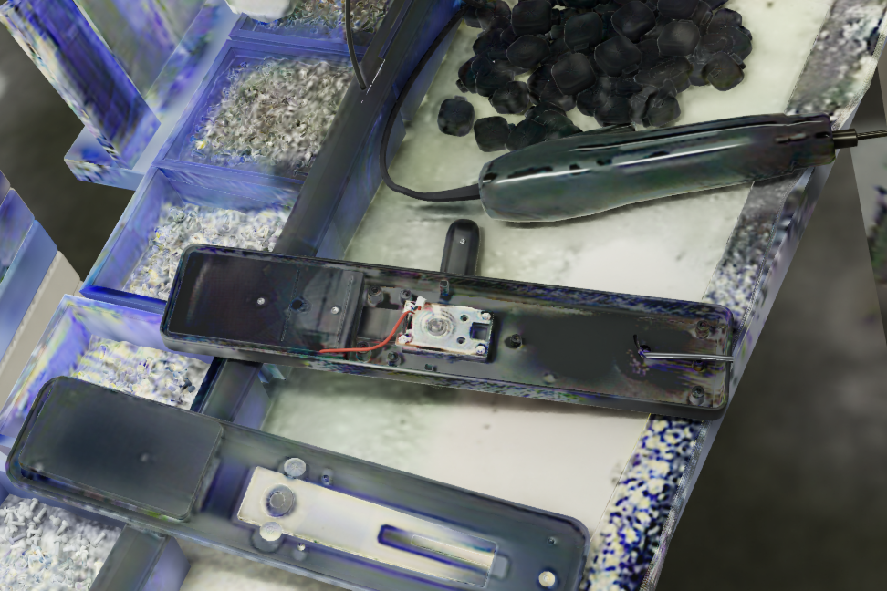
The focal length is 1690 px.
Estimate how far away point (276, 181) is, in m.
1.150
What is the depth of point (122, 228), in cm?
117.3
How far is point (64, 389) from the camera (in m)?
1.036
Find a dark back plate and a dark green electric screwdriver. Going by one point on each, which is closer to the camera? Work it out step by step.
Dark back plate: pixel (380, 550), depth ≈ 97.9 cm
Dark green electric screwdriver: pixel (561, 167), depth ≈ 110.7 cm
Compare the depths: 97.9 < 110.7
Closer to the camera: dark back plate
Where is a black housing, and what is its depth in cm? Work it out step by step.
Location: (272, 302)
Edges: (176, 269), (732, 337)
Size in pixels = √((732 - 176)² + (337 - 269)²) = 560 px
True size ≈ 34.9 cm
Depth = focal length · true size / size in pixels = 1690 · 34.9 / 560 = 105.3 cm
